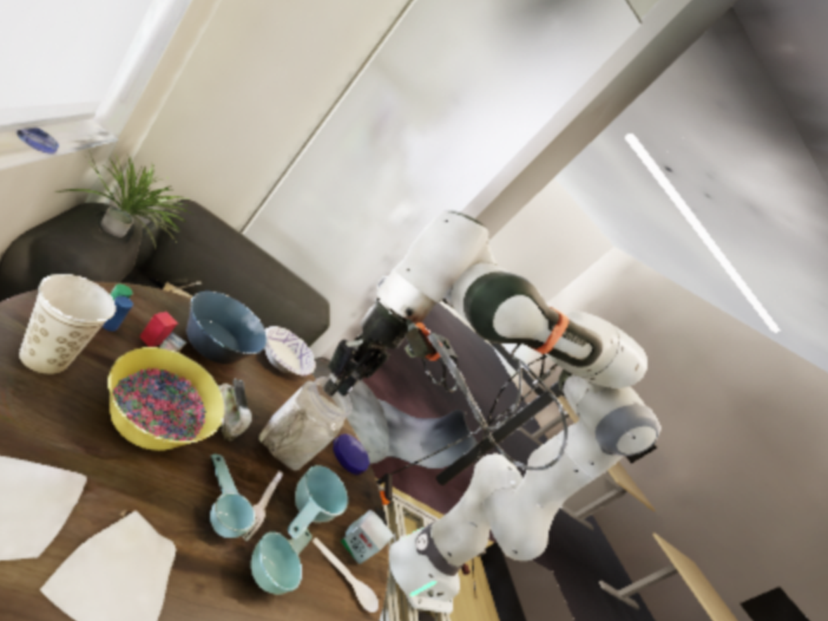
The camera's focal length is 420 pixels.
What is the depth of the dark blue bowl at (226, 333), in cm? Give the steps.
Real size ≈ 16.4 cm
Opposite edges: (191, 298), (249, 356)
Size in the image = sqrt((249 - 191)^2 + (356 - 298)^2) = 82 px
Distance from the camera = focal length * real size / size in the image = 420 * 16.4 / 82 = 84.0 cm
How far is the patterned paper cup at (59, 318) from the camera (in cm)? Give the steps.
Real size ≈ 13.9 cm
Opposite edges: (22, 361), (91, 281)
Size in the image = sqrt((91 - 22)^2 + (361 - 281)^2) = 106 px
Distance from the camera = focal length * real size / size in the image = 420 * 13.9 / 106 = 55.1 cm
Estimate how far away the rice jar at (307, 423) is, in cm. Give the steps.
Real size ≈ 10.8 cm
Opposite edges: (286, 401), (328, 444)
Size in the image = sqrt((328 - 286)^2 + (444 - 401)^2) = 60 px
Distance from the camera = focal length * real size / size in the image = 420 * 10.8 / 60 = 75.6 cm
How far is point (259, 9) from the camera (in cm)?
172.2
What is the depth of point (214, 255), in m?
1.92
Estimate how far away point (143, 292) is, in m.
0.84
